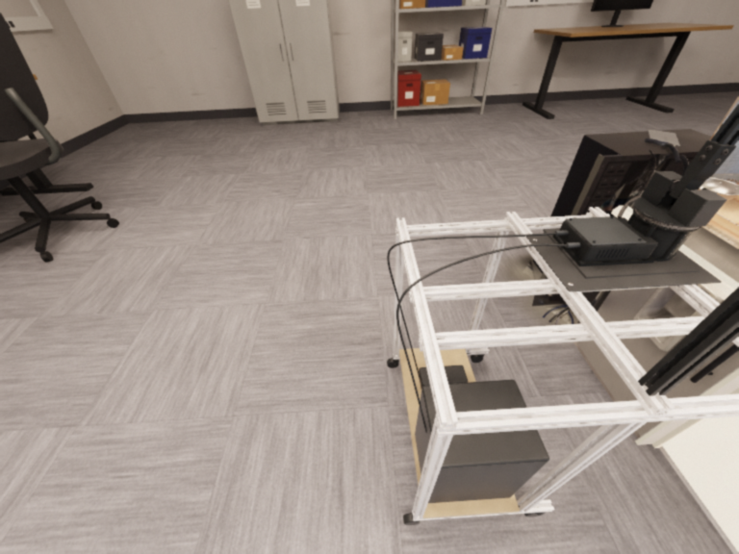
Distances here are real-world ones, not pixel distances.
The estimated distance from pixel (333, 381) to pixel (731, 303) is 96.2 cm.
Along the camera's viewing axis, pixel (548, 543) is 71.8 cm out.
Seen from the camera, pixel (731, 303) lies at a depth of 27.7 cm.
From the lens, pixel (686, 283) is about 50.2 cm away.
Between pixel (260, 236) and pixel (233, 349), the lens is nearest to pixel (233, 349).
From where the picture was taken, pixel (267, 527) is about 76.0 cm away.
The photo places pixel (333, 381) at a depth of 105.2 cm.
